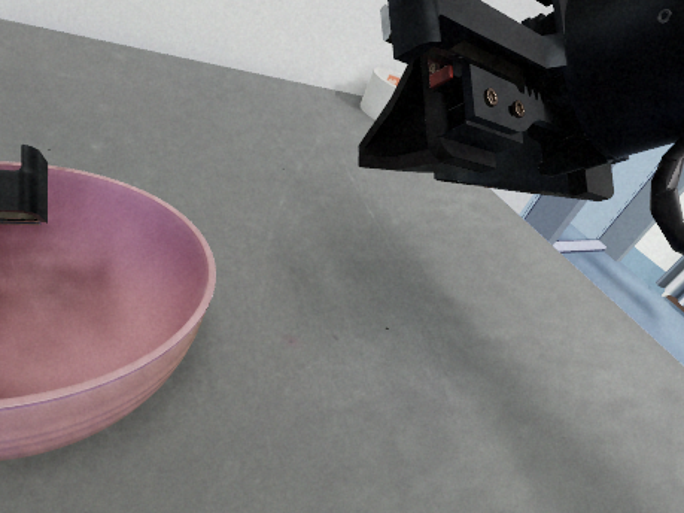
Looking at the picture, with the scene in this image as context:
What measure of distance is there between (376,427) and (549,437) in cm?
14.8

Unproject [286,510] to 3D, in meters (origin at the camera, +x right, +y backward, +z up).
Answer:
(-0.028, -0.232, -0.133)

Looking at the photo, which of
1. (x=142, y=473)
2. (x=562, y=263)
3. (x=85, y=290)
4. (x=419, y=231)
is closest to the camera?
(x=142, y=473)

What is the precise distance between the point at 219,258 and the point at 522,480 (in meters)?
0.274

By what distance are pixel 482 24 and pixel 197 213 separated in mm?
325

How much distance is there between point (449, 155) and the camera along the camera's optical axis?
13.7cm

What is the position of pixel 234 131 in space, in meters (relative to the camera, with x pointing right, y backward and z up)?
(-0.125, -0.548, 0.145)

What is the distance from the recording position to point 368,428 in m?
0.290

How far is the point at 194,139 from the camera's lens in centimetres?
50.0

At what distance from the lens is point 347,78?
816mm

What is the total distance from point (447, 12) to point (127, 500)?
0.773 ft

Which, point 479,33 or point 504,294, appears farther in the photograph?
point 504,294

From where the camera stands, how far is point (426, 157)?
0.503ft

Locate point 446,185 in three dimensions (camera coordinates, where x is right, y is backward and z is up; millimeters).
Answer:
(152, -662, 101)

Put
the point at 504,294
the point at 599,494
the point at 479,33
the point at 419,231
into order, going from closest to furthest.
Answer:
the point at 479,33 < the point at 599,494 < the point at 504,294 < the point at 419,231

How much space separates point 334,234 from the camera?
45.4 centimetres

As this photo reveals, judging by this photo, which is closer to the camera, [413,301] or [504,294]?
[413,301]

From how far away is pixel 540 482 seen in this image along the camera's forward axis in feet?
0.998

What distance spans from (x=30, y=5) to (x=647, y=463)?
79.7cm

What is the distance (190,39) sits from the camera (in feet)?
2.178

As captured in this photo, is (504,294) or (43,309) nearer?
(43,309)

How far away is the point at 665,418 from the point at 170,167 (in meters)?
0.522

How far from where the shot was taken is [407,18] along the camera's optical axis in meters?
0.111
